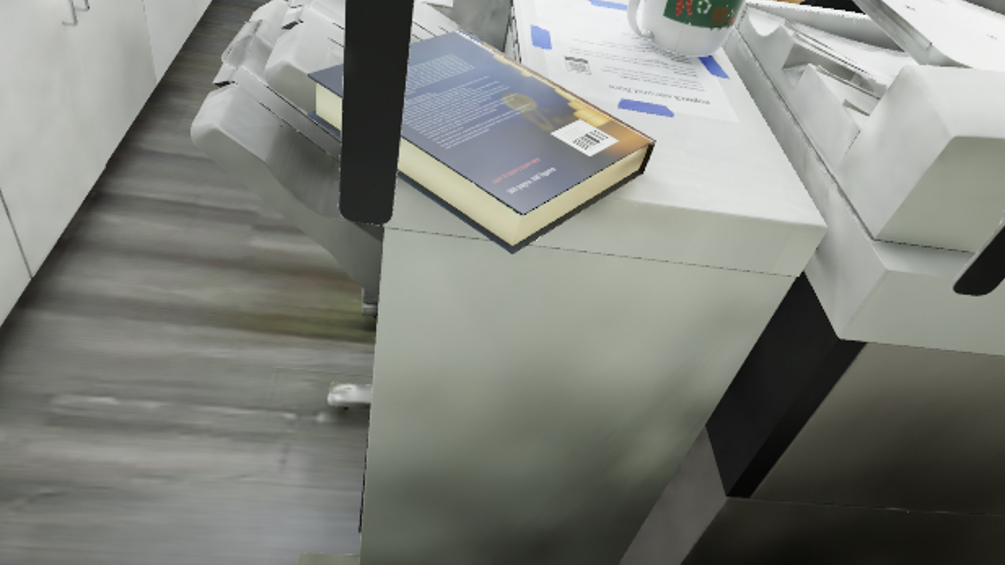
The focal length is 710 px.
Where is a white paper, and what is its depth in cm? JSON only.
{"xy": [670, 82], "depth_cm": 82.9}
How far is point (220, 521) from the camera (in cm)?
137.6
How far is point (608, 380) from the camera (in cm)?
80.2
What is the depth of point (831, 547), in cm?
93.6
